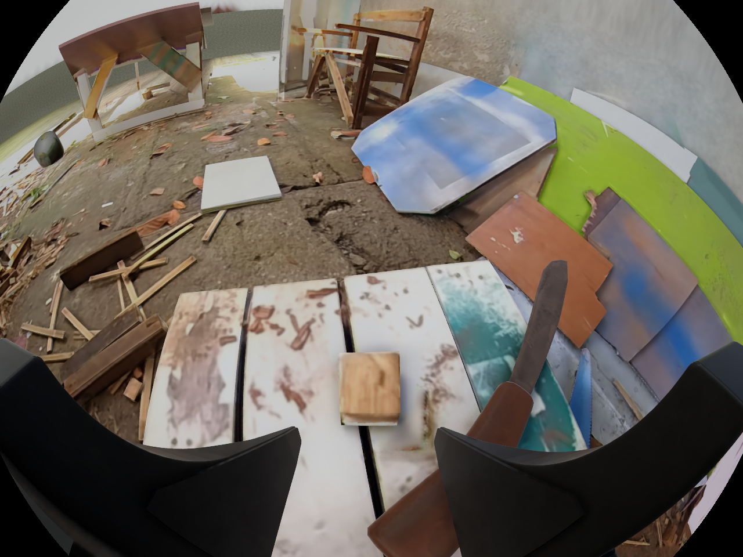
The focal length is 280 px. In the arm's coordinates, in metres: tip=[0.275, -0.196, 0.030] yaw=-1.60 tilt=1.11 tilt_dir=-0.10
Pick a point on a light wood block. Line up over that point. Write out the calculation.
Light wood block: pixel (362, 373)
Spot straight below the gripper: (354, 452)
Gap right in the picture ≈ 0.002 m
Gap up in the picture ≈ 0.050 m
Picture right, in the arm's axes = (cos(yaw), sin(yaw)) = (cos(-1.60), sin(-1.60)) = (-0.029, -1.000)
Picture up, in the arm's axes = (-sin(yaw), cos(yaw)) = (1.000, -0.029)
Move = gap right × picture right + gap up × picture up = 0.002 × (-0.029, -1.000) + 0.050 × (1.000, -0.029) = (0.050, -0.003) m
New position = tip + move = (0.275, -0.196) + (0.050, -0.003) = (0.325, -0.199) m
Length of the move = √(0.050² + (-0.003)²) = 0.050 m
Already lined up (within 0.02 m)? 0.050 ≥ 0.02, so no
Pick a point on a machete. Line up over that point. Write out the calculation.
Machete: pixel (496, 426)
Spot straight below the gripper: (354, 452)
Gap right in the picture ≈ 0.083 m
Gap up in the picture ≈ 0.006 m
Picture right, in the arm's axes = (cos(yaw), sin(yaw)) = (cos(-1.60), sin(-1.60)) = (-0.029, -1.000)
Picture up, in the arm's axes = (-sin(yaw), cos(yaw)) = (1.000, -0.029)
Move = gap right × picture right + gap up × picture up = 0.083 × (-0.029, -1.000) + 0.006 × (1.000, -0.029) = (0.004, -0.083) m
New position = tip + move = (0.275, -0.196) + (0.004, -0.083) = (0.279, -0.279) m
Length of the move = √(0.004² + (-0.083)²) = 0.083 m
Already lined up (within 0.02 m)? 0.083 ≥ 0.02, so no
